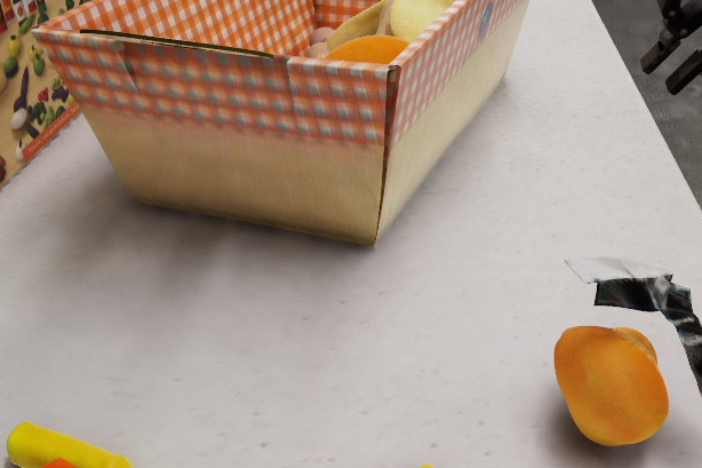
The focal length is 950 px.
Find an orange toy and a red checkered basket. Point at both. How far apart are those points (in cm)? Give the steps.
Orange toy: pixel (619, 389), depth ≈ 30.0 cm
Red checkered basket: pixel (326, 155), depth ≈ 41.5 cm
Difference across the image ≈ 13.0 cm
Depth difference = 41.5 - 30.0 = 11.5 cm
Straight-line distance = √(difference across the image² + depth difference²) = √(13.0² + 11.5²) = 17.4 cm
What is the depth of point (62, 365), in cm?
37.7
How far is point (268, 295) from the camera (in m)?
0.414
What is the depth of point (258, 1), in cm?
58.9
